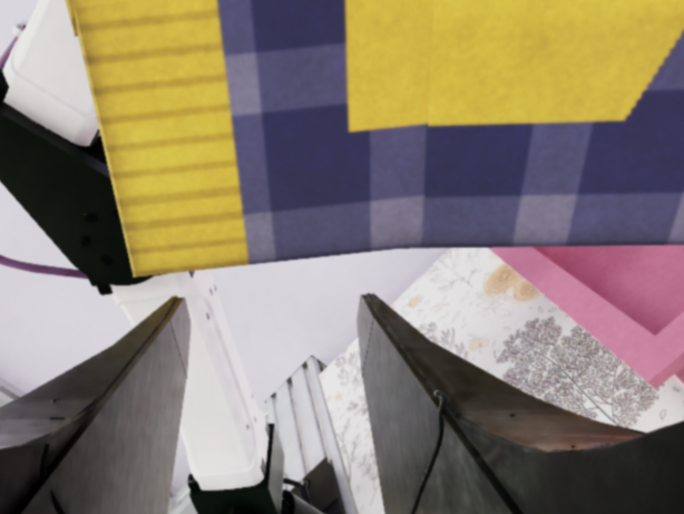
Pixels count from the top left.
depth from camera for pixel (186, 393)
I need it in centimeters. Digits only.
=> 43.2
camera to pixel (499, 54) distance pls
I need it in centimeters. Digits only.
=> 15.8
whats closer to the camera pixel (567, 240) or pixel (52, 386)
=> pixel (52, 386)
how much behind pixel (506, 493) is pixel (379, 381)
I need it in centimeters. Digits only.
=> 6.0
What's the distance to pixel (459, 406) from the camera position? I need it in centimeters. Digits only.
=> 8.1
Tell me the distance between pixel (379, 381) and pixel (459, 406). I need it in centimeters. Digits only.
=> 4.3
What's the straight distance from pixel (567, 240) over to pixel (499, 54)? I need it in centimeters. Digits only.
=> 5.4
